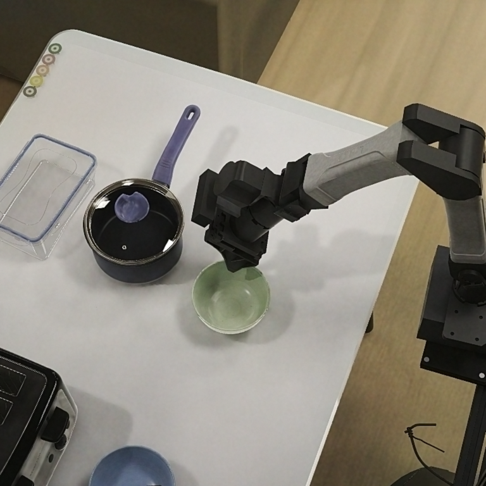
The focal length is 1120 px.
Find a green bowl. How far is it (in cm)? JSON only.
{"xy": [225, 297], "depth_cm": 189.9}
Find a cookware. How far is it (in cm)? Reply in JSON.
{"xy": [130, 206], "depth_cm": 185.0}
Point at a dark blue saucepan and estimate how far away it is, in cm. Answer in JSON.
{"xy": [167, 261], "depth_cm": 188.3}
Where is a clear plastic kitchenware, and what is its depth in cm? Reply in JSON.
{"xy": [50, 185], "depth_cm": 192.8}
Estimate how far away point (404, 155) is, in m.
1.47
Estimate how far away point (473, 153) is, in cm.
150.2
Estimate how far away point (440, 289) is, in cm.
184.6
